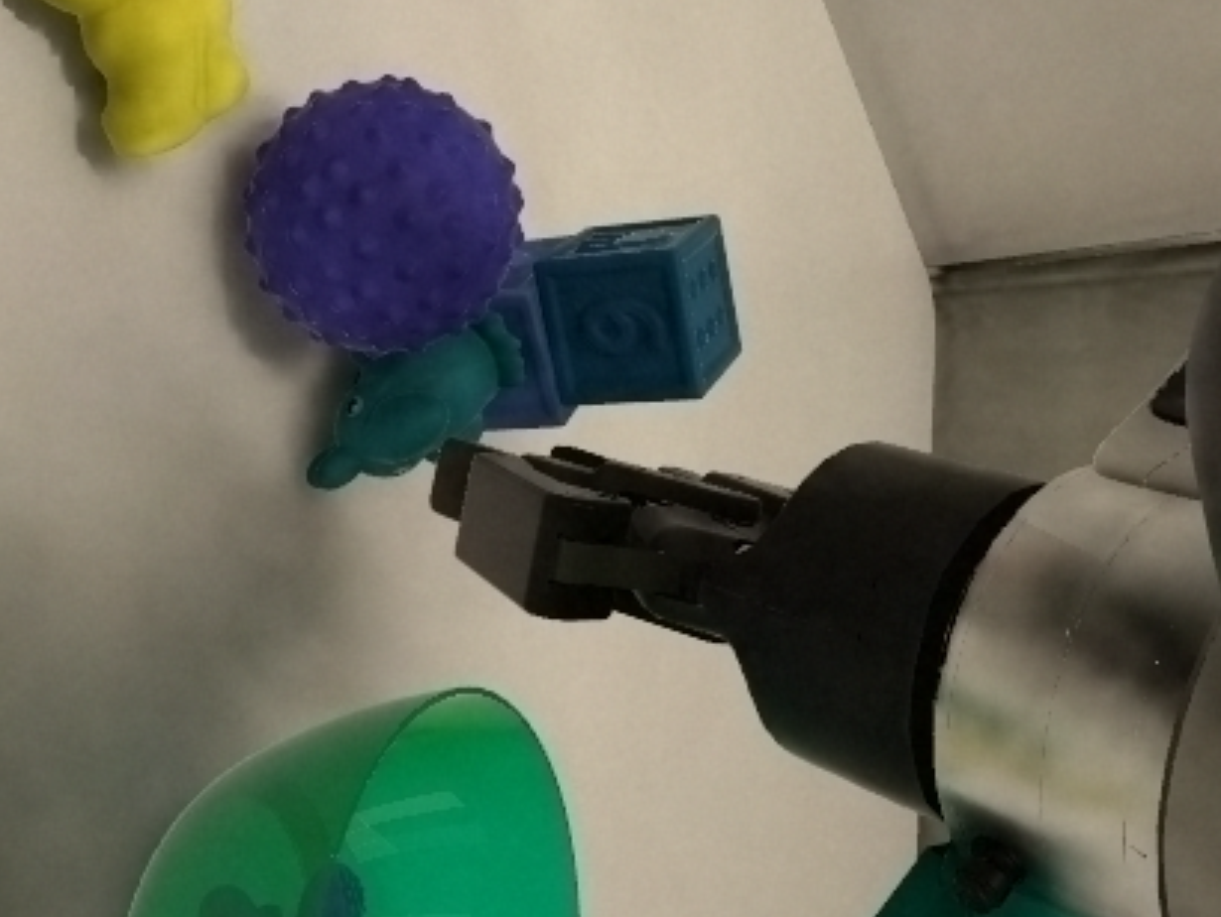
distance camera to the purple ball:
447 mm
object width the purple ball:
80 mm
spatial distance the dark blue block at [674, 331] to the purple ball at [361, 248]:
137 mm
